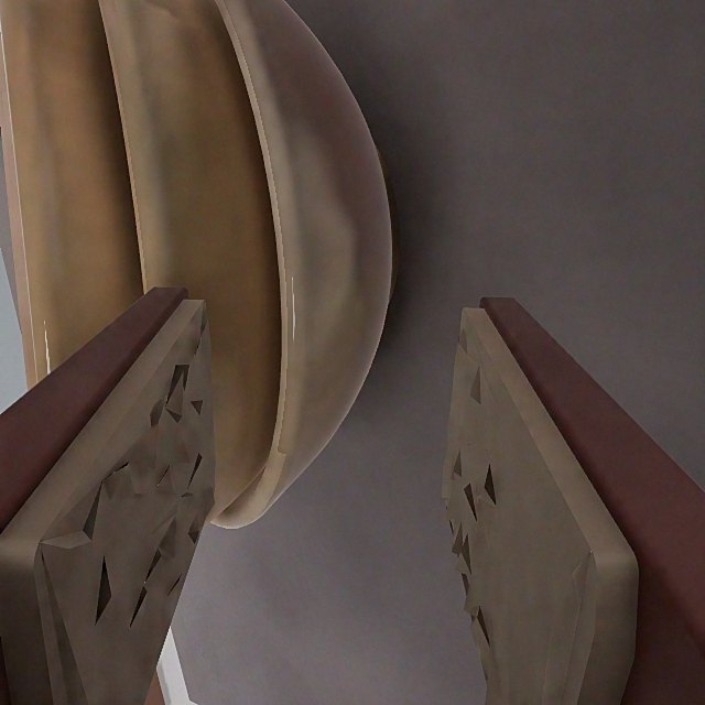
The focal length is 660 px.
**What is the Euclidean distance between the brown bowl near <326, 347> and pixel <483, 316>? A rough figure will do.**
Approximately 0.05 m

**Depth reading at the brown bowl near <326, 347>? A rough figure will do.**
Approximately 0.11 m

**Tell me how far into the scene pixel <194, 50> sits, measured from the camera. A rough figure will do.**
Approximately 0.10 m

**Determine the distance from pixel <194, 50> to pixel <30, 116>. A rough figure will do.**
Approximately 0.03 m

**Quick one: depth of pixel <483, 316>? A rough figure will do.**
Approximately 0.06 m

